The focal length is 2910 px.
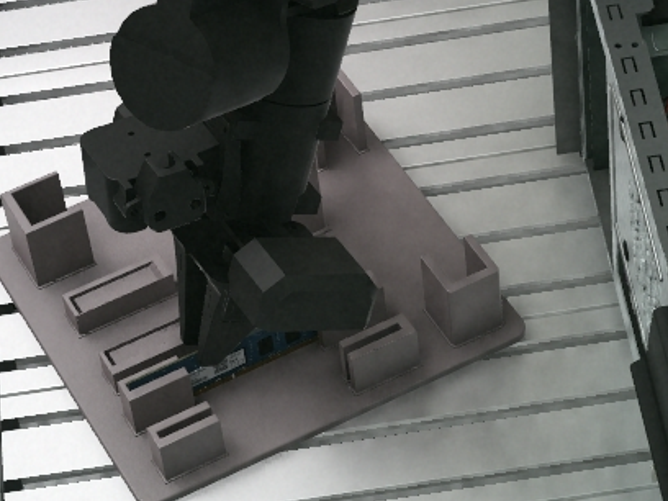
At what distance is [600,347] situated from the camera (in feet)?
4.819

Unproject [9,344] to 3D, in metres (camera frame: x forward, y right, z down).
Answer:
(1.508, -0.169, 0.049)

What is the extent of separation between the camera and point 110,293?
150.1 centimetres

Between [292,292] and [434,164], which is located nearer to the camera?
[292,292]

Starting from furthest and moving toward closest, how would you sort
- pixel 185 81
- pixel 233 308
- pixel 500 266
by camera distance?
1. pixel 500 266
2. pixel 233 308
3. pixel 185 81

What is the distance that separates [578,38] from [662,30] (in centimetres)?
10.3

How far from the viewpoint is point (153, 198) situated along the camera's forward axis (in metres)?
1.329

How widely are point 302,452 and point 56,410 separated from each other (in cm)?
13.1

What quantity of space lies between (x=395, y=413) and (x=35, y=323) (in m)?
0.199

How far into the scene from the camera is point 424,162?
5.155 ft

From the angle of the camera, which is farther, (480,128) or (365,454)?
(480,128)

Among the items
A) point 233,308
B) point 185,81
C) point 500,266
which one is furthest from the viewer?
point 500,266

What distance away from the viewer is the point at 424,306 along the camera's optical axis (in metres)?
1.491

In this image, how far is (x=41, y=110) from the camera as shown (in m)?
1.628

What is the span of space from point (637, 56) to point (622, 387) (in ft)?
0.599

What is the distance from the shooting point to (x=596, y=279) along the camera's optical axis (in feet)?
4.967

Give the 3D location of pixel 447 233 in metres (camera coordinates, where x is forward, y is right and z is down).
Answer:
(1.525, 0.060, -0.009)

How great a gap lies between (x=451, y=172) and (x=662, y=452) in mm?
347

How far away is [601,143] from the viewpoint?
152.5 centimetres

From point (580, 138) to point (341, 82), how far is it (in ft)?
0.429

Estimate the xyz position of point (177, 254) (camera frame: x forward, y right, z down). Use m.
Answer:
(1.438, -0.077, 0.002)

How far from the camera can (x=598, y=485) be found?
1.409 meters
